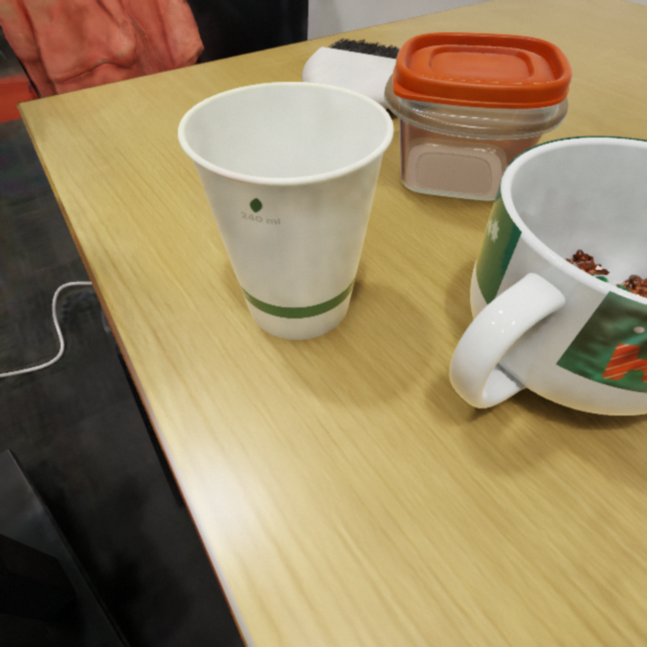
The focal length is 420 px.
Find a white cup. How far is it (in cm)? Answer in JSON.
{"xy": [293, 195], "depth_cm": 15.4}
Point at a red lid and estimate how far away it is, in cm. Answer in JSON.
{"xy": [465, 60], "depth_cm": 29.7}
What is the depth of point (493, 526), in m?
0.17
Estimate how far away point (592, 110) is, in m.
0.43
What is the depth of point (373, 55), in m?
0.46
